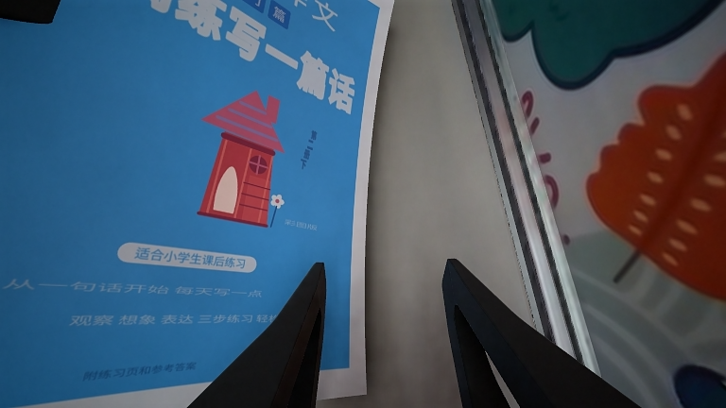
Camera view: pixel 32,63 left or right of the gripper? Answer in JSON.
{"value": "left"}
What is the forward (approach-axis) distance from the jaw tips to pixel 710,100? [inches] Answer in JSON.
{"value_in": 2}
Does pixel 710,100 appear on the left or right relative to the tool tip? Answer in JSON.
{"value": "right"}
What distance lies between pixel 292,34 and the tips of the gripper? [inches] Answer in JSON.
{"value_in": 5}
